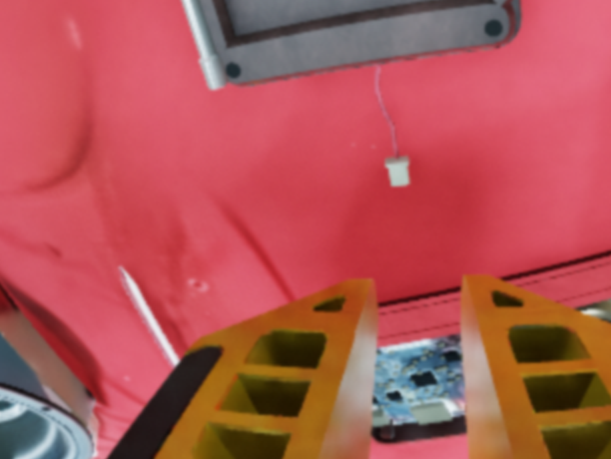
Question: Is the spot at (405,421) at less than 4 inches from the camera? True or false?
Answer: False.

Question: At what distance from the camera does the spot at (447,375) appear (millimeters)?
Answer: Approximately 168 millimeters.

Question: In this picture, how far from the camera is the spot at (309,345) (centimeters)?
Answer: Approximately 8 centimeters.

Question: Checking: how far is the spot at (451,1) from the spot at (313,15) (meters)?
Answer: Approximately 0.03 meters.

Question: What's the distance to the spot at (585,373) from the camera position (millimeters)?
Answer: Approximately 61 millimeters.

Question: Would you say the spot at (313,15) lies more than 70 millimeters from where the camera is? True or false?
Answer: True.

